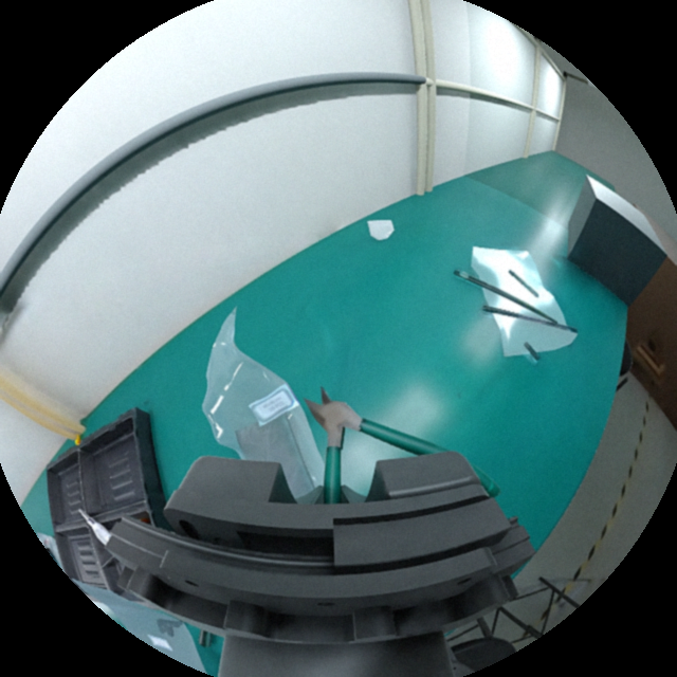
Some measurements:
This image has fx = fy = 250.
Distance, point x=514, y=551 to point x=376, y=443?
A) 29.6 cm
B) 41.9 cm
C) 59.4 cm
A

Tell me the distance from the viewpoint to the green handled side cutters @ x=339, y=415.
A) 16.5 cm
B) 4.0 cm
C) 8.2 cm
A

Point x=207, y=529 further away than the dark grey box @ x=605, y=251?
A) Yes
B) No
B

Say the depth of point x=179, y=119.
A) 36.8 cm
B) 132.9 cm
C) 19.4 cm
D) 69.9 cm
C

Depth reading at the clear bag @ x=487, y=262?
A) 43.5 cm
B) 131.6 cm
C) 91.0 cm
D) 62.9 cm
A

